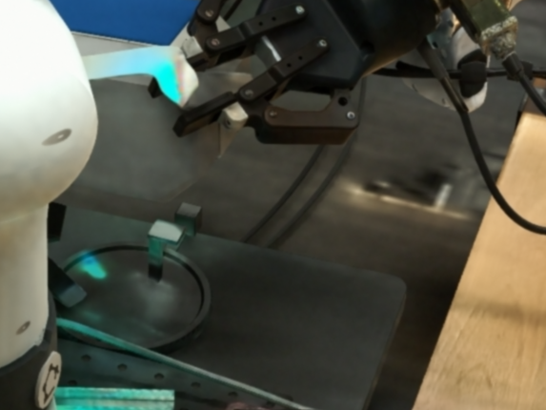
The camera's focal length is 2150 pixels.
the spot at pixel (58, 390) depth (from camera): 1.36 m
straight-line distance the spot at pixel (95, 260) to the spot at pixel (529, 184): 0.34 m
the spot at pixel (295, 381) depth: 1.43 m
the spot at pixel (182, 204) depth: 1.54 m
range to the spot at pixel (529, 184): 1.63 m
